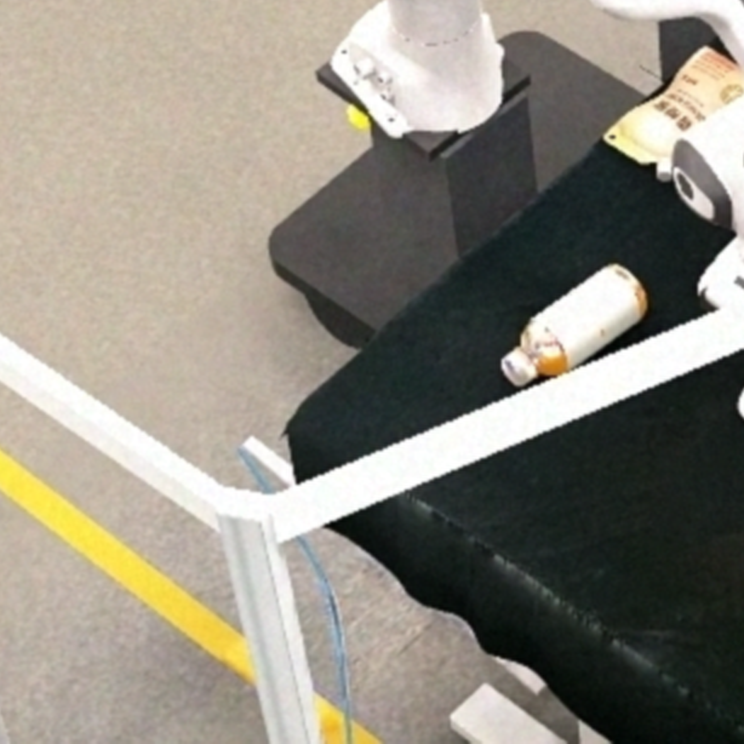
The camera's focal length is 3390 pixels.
Q: Distance of the drink bottle at pixel (553, 338) from the lens (m)?
A: roughly 3.79m
Q: How wide do my fingers need to spread to hold the drink bottle at pixel (553, 338) (m)?
A: roughly 0.07m
Q: Measure the drink bottle at pixel (553, 338) for me, longest side. [m]
A: roughly 0.16m
